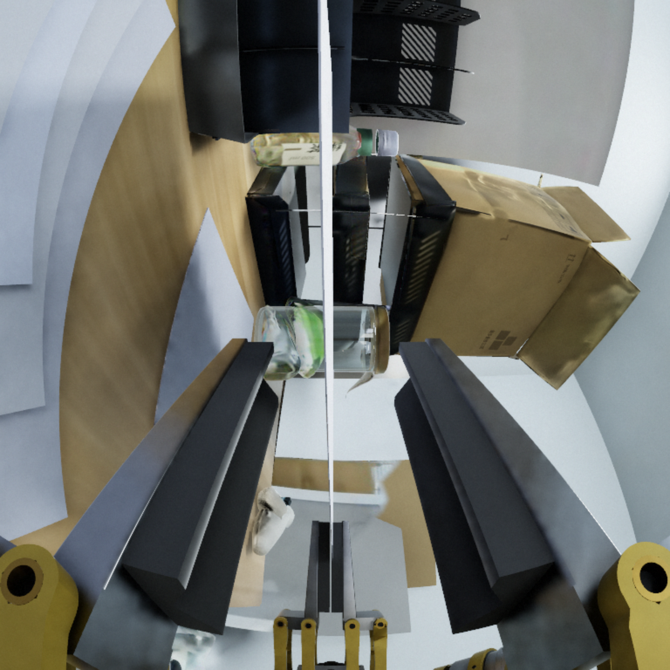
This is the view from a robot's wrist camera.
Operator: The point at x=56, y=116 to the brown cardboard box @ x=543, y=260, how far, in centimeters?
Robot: 58.8 centimeters
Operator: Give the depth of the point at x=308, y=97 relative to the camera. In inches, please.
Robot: 9.2 inches
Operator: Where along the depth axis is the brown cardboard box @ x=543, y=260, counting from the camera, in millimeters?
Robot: 455 millimeters
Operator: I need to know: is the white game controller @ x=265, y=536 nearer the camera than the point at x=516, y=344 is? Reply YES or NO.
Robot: YES
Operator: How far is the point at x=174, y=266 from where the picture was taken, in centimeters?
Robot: 21.6 centimeters
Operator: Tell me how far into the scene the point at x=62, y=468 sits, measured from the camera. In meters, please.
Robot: 0.099 meters
